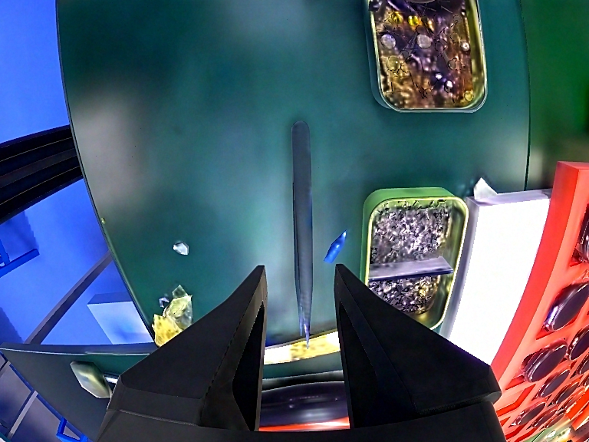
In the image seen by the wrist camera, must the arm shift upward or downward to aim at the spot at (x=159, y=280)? down
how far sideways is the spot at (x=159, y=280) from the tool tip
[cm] left: 9.1 cm
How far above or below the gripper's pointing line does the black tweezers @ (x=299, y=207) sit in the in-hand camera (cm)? up: 0.9 cm
